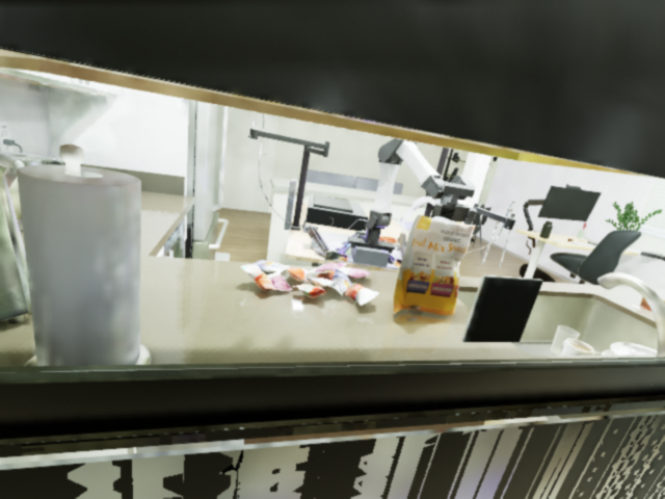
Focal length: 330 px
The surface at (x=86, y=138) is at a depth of 63.5 inches.
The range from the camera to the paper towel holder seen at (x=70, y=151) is 16.2 inches.
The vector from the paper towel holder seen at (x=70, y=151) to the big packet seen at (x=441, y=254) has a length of 30.5 inches.
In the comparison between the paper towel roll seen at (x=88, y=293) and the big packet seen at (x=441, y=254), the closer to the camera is the paper towel roll.
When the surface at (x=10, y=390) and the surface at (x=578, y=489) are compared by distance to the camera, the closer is the surface at (x=10, y=390).
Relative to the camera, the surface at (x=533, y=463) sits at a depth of 26.2 inches.
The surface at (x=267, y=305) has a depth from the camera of 31.9 inches.
